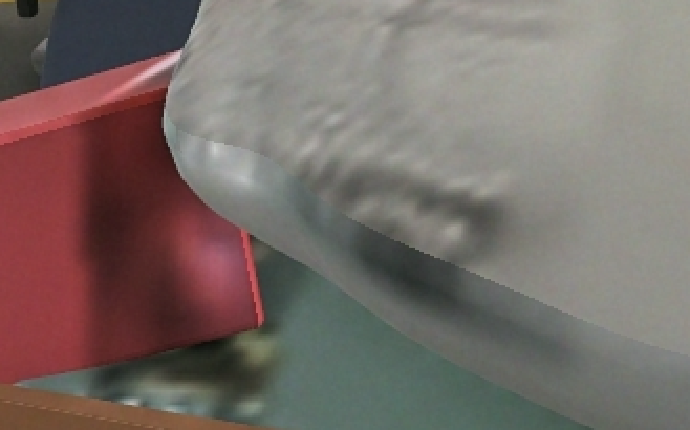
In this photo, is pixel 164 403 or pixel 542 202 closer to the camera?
pixel 542 202

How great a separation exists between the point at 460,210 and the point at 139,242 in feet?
0.40

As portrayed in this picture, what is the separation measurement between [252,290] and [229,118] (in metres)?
0.07

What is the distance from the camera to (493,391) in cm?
26.8

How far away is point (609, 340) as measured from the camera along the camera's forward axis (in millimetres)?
174

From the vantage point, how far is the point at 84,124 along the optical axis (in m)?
0.31

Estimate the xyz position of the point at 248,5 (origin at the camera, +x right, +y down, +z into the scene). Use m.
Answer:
(-0.018, -0.039, 0.274)

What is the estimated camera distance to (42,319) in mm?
305

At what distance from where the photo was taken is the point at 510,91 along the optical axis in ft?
0.70

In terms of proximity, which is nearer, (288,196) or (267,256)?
(288,196)

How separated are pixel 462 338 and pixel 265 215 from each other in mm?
51

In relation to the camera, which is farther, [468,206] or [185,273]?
[185,273]

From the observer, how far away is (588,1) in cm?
22.9

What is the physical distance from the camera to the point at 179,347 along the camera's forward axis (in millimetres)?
301

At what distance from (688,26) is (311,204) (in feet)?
0.20

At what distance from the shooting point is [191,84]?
0.26 metres

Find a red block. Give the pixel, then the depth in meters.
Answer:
(84,185), 0.307 meters

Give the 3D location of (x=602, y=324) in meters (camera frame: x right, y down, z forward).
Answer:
(0.030, 0.013, 0.175)
